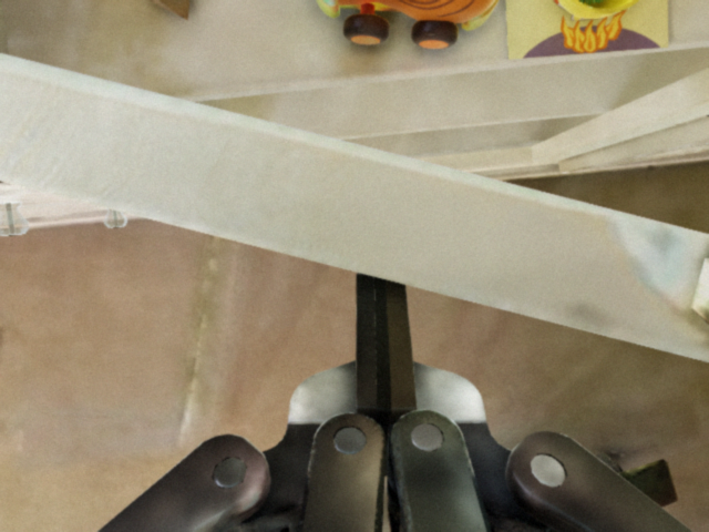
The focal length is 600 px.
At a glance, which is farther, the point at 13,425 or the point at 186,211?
the point at 13,425

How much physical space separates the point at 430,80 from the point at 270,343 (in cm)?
59.9

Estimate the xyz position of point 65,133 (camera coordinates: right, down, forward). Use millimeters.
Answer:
(-58, -26, 119)

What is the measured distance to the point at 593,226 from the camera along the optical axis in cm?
11.8

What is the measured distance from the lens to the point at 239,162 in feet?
0.39

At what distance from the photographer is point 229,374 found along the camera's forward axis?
110.0cm

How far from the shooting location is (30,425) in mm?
1119

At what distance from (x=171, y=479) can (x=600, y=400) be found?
44.28 inches

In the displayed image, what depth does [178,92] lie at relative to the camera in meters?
0.39

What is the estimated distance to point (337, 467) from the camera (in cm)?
9.2

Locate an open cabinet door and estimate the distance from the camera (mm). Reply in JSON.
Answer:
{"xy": [215, 146], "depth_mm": 119}

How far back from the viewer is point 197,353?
43.24 inches

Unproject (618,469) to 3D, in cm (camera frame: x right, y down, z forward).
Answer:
(46.2, 35.5, 104.5)

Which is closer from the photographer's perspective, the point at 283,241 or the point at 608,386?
the point at 283,241

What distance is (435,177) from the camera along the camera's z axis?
0.12m

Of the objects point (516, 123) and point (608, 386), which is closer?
point (516, 123)

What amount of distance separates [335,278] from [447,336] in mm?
228

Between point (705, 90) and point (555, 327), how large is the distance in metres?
0.66
